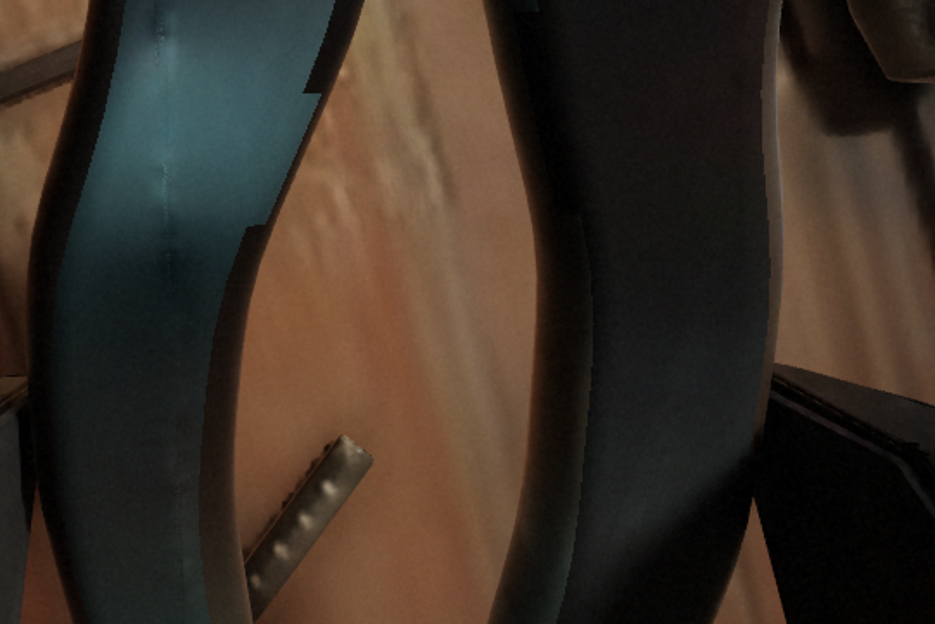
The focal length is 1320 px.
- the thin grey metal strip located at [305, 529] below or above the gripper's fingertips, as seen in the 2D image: Below.
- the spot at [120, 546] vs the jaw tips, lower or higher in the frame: Lower.
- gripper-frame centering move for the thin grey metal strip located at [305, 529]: Left by 0.6 centimeters, down by 5.3 centimeters.
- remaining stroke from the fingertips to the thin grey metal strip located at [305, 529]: 4.8 centimeters.
